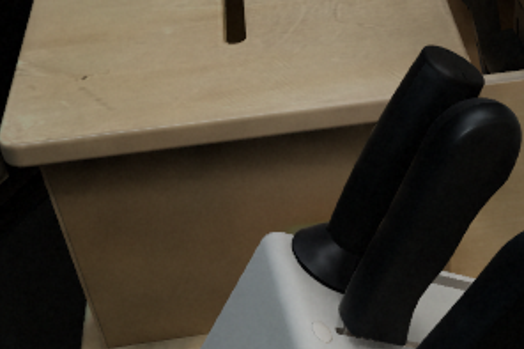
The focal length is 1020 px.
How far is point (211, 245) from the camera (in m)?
0.357
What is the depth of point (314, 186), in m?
0.347
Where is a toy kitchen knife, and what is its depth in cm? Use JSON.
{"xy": [477, 147], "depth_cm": 19.5}
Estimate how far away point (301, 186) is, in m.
0.346
